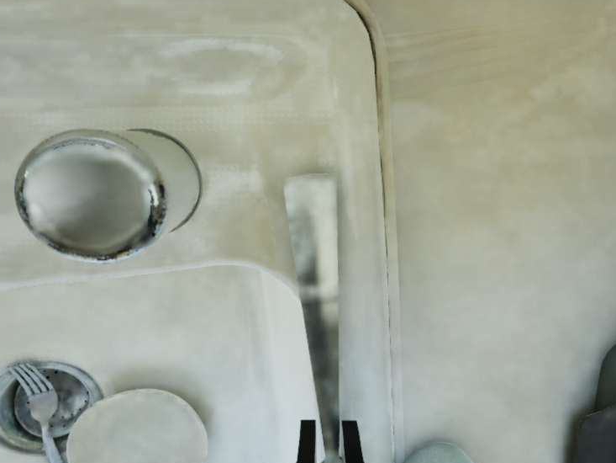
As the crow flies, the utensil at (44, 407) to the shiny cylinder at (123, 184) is 0.42 m.
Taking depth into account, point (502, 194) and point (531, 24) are 0.10 m apart.
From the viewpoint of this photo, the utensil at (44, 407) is 0.37 m away.
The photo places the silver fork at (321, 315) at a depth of 0.13 m.
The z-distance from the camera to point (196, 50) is 0.13 m.
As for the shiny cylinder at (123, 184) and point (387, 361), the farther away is point (387, 361).
